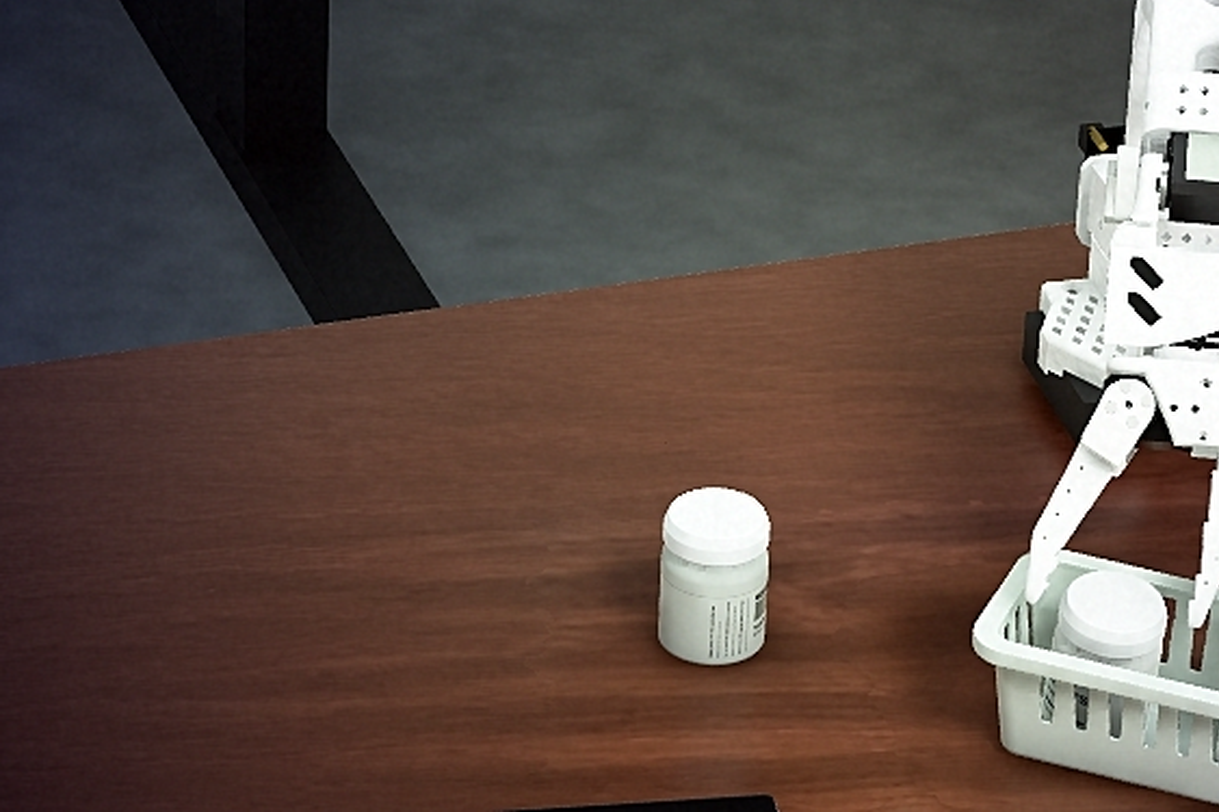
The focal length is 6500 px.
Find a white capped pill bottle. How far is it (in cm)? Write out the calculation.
Location: (717, 525)
Edge pixels: (710, 664), (718, 489)
Size in the image = sqrt((718 - 710)^2 + (664 - 489)^2) = 175 px
True size ≈ 6.9 cm
Depth = focal length * true size / size in the image = 6500 * 6.9 / 175 = 256.3 cm
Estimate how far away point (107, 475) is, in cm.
264.6
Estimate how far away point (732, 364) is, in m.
2.751
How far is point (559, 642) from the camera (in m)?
2.555
